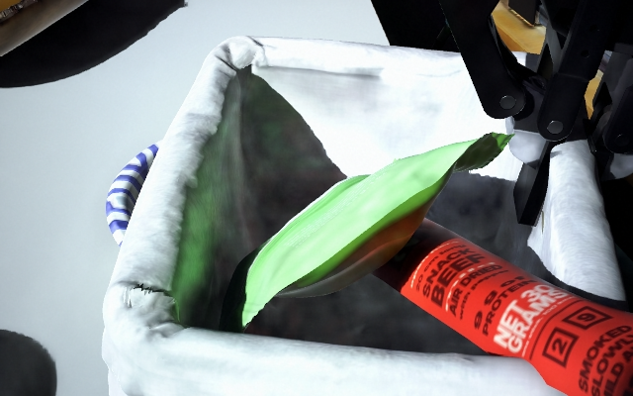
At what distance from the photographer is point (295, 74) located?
0.40 meters

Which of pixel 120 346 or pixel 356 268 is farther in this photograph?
pixel 356 268

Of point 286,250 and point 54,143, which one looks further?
point 54,143

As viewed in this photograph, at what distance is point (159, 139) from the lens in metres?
0.64

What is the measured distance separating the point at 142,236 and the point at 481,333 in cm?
10.5

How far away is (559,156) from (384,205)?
0.08 meters

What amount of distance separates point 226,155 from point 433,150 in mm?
106

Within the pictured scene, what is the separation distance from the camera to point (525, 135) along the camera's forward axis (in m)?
0.34

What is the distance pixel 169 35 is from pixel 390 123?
39.1 cm

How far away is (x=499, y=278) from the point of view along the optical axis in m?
0.28

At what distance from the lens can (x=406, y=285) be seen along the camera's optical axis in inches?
12.61

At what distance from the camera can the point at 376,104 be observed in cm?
40.5

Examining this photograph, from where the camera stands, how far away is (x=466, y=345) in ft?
1.19

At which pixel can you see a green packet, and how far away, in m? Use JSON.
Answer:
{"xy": [337, 234], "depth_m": 0.283}

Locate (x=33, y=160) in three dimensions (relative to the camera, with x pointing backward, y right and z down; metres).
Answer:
(-0.621, -0.177, -0.023)

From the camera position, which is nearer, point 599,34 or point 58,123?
point 599,34

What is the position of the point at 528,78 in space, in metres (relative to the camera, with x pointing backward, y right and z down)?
(-0.337, 0.072, -0.040)

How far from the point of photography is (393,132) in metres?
0.41
